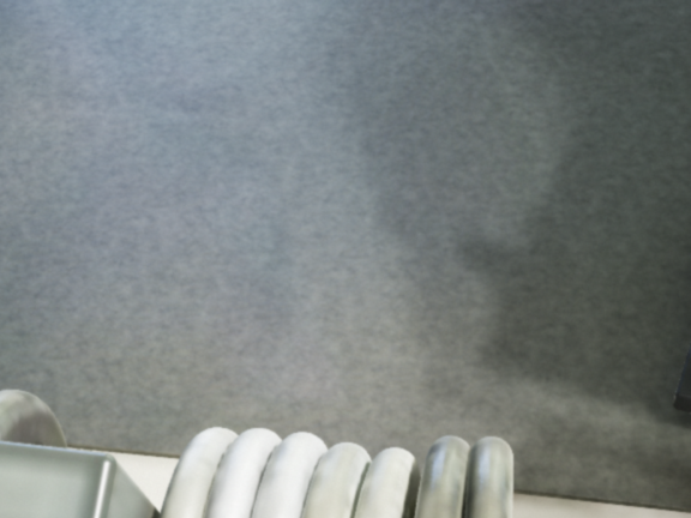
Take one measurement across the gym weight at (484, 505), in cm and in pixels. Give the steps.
True span ~ 1.4 cm
Edge pixels: (465, 505), (511, 507)
Span in pixels = sqrt((511 - 465)**2 + (507 - 505)**2) = 46 px
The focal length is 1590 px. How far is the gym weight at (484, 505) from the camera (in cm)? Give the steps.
Depth = focal length * true span / span in pixels = 1590 * 1.4 / 46 = 48.4 cm
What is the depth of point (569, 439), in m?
1.866
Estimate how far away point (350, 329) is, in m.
2.000
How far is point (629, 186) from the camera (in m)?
2.156
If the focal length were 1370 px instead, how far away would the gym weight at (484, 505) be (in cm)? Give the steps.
Depth = focal length * true span / span in pixels = 1370 * 1.4 / 46 = 41.7 cm
